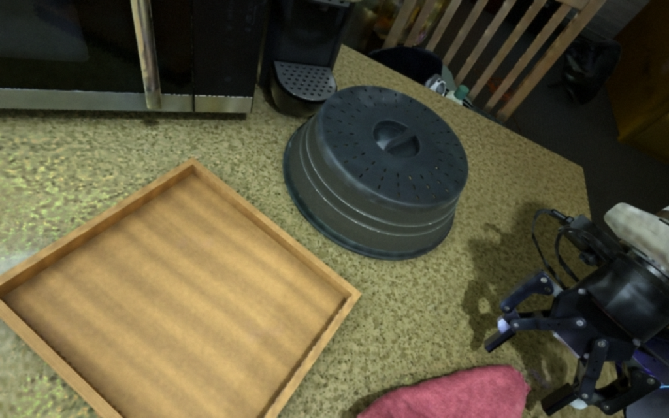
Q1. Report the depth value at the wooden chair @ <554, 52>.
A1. 963 millimeters

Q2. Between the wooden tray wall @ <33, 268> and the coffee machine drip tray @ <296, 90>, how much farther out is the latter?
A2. 180 millimeters

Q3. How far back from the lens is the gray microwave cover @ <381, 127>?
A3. 476 millimeters

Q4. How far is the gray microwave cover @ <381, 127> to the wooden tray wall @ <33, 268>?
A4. 400 millimeters

